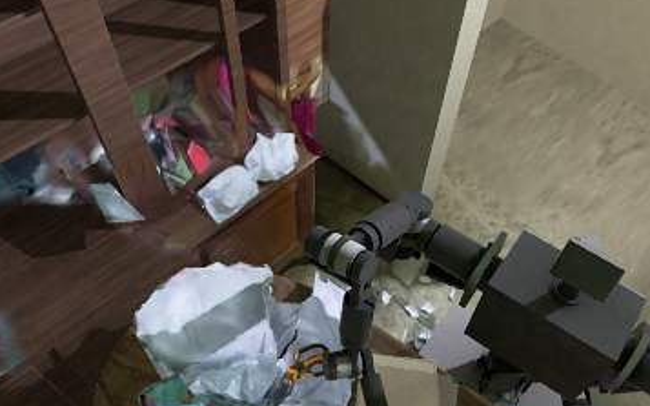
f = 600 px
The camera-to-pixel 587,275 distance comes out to 3.3 feet.
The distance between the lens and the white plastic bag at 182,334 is 4.4 feet.
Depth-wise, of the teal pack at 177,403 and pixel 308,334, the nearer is the teal pack at 177,403.
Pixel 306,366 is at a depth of 4.8 feet.
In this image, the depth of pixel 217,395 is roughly 4.3 feet.
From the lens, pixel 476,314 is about 4.3 feet away.
